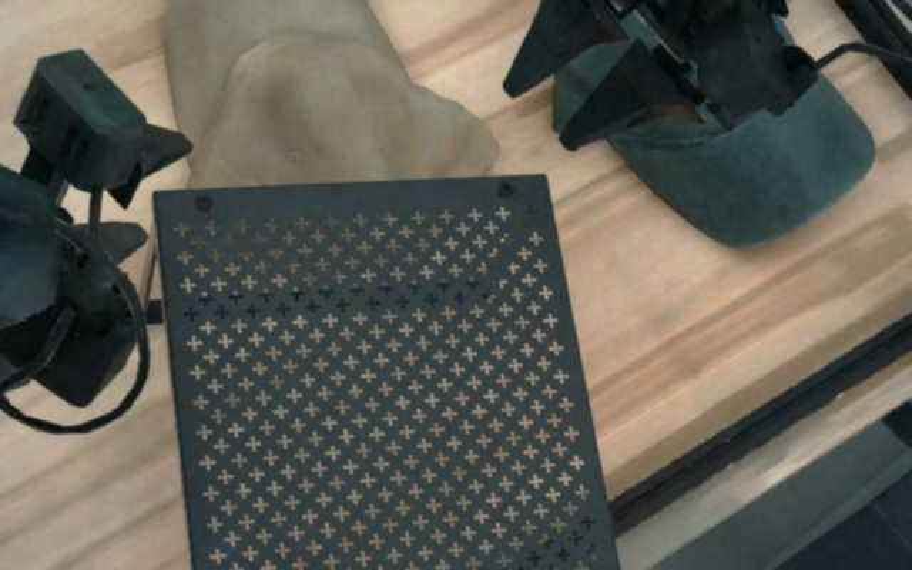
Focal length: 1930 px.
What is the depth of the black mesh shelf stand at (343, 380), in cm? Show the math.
Actual size ≈ 21.8 cm
Edges: (171, 388), (584, 371)
Apparent size = √((584 − 171)² + (388 − 371)²) = 413 px
Distance = focal length × actual size / apparent size = 1930 × 21.8 / 413 = 101.9 cm
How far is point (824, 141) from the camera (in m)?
1.24
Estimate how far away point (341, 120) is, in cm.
113.6
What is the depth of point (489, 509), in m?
0.98
